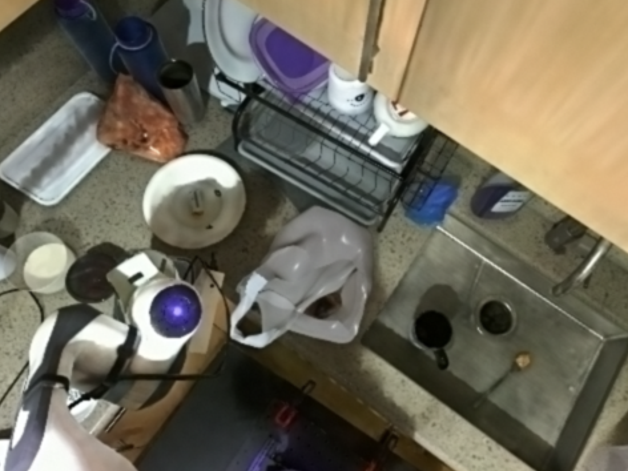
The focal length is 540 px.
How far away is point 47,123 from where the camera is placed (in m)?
1.332

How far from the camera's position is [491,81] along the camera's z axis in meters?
0.568

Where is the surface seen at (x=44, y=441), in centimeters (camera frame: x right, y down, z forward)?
(-26.1, 19.8, 58.0)

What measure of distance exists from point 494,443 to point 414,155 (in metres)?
0.647

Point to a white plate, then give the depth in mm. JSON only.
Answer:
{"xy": [209, 174], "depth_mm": 1301}

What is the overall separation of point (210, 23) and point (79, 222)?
24.59 inches

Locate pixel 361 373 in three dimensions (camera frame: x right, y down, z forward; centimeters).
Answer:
(11.0, 29.2, 120.1)

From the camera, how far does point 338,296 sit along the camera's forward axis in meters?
1.238

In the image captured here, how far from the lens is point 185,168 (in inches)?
50.93

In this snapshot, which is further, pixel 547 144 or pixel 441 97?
pixel 441 97

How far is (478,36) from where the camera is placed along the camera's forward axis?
0.524 m

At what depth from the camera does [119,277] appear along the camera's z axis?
2.805 feet

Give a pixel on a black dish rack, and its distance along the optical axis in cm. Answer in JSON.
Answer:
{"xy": [459, 173], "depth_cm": 127.0}

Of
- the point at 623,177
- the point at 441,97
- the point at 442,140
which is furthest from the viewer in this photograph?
the point at 442,140

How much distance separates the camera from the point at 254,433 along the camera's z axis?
1.166 m

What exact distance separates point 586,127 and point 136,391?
633 mm

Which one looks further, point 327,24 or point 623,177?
point 327,24

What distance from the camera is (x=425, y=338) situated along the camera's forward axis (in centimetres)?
136.4

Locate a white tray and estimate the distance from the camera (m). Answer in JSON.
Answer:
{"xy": [45, 165], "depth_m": 1.305}

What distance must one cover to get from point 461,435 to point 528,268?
1.367 ft
